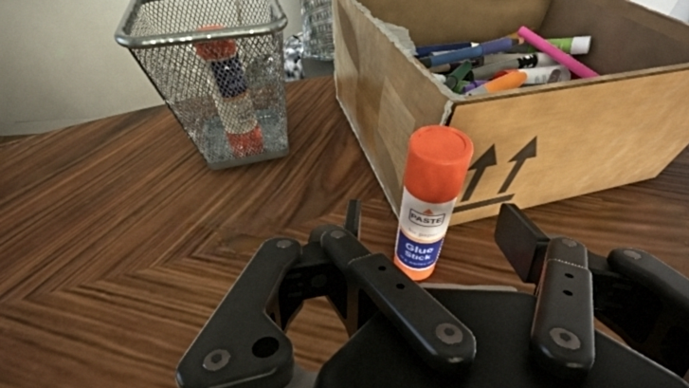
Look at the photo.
- You're looking through the wrist camera. How would you move to aim straight at the pen near (584, 72)? Round it. Reply in plain English.
- Jog 0.16 m to the right and 0.06 m up.
- You're looking through the wrist camera. How would you move to aim straight at the marker near (563, 45)? Round it. Reply in plain English.
- Jog 0.15 m to the right and 0.09 m up.
- You're looking through the wrist camera. How would you move to aim straight at pixel (673, 100)? Round it. Reply in plain English.
- Jog 0.15 m to the right and 0.05 m up.
